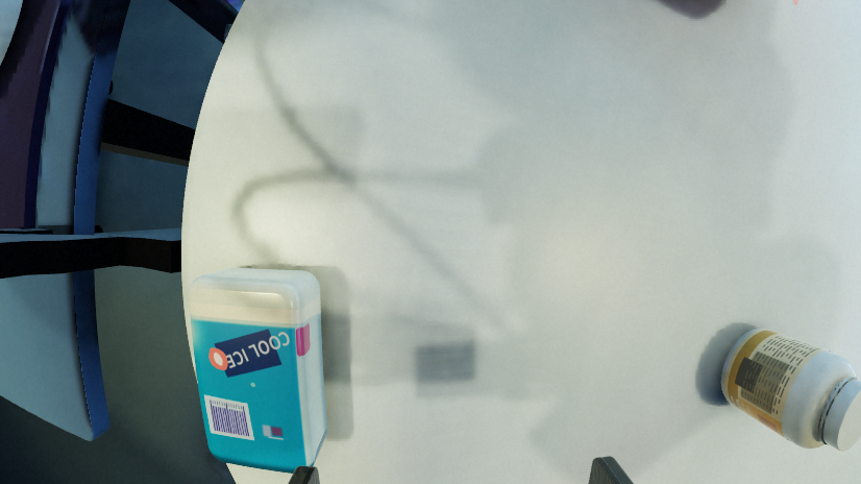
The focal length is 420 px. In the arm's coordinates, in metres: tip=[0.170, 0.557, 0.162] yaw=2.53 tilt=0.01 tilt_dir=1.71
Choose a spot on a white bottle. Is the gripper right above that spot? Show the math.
White bottle: at (778, 397)
Spot straight below the gripper: (443, 376)
Offset right in the image ≈ 0.178 m
Offset up in the image ≈ -0.012 m
Image right, in the arm's axes = (cos(yaw), sin(yaw)) = (cos(2.53), sin(2.53)) = (-0.819, 0.574)
Image up, in the arm's axes = (-sin(yaw), cos(yaw)) = (-0.574, -0.819)
Move = offset right × image right + offset up × image up = 0.178 × (-0.819, 0.574) + (-0.012) × (-0.574, -0.819) = (-0.139, 0.112) m
Target = tip + move = (0.170, 0.557) + (-0.139, 0.112) = (0.031, 0.669) m
Length of the move = √((-0.139)² + 0.112²) = 0.179 m
Lined up (within 0.02 m)? 0.179 ≥ 0.02, so no
